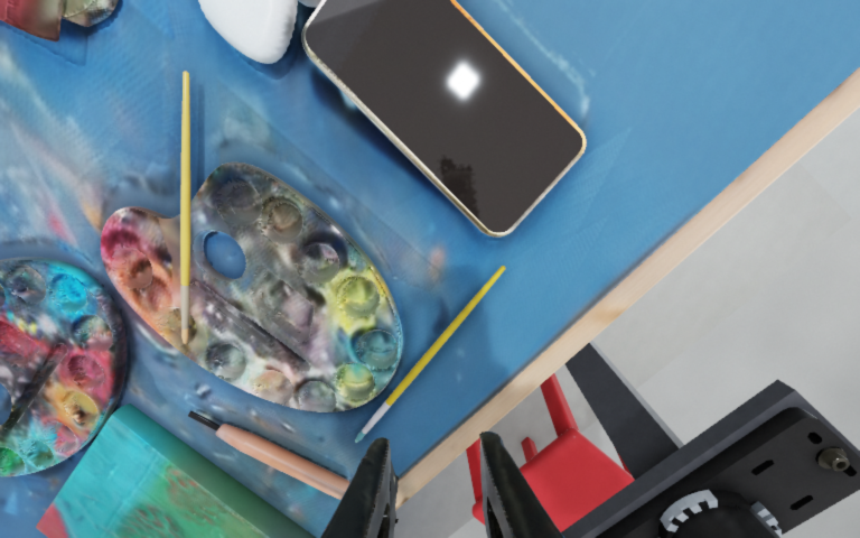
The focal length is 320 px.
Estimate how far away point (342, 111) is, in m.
0.190
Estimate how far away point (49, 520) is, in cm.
27.8
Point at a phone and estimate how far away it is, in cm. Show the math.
Pixel: (459, 72)
Edges: (391, 141), (493, 39)
Size in pixels = sqrt((493 - 391)**2 + (141 - 39)**2) = 144 px
True size ~ 7.2 cm
Depth = focal length * true size / size in pixels = 320 * 7.2 / 144 = 16.0 cm
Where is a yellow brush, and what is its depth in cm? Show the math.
Pixel: (186, 114)
Edges: (185, 70), (185, 344)
Size in pixels = 344 - 70 = 274 px
True size ~ 17.0 cm
Depth = focal length * true size / size in pixels = 320 * 17.0 / 274 = 19.9 cm
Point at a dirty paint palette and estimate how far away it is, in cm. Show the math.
Pixel: (265, 331)
Edges: (171, 216), (385, 387)
Size in pixels = sqrt((385 - 171)**2 + (387 - 216)**2) = 274 px
True size ~ 17.7 cm
Depth = focal length * true size / size in pixels = 320 * 17.7 / 274 = 20.7 cm
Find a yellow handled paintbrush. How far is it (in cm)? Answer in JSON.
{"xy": [409, 379], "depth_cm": 22.3}
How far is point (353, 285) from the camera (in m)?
0.213
